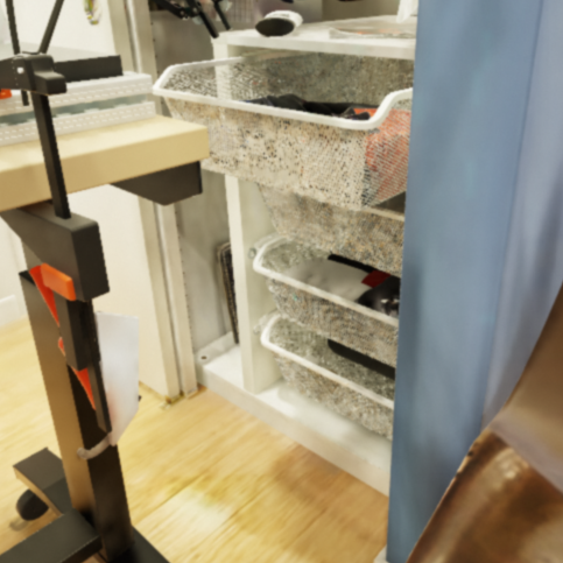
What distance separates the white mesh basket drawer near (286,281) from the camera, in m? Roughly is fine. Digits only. 1.16
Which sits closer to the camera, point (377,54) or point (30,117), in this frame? point (30,117)
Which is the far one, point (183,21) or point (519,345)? point (183,21)
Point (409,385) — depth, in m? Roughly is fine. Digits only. 0.79
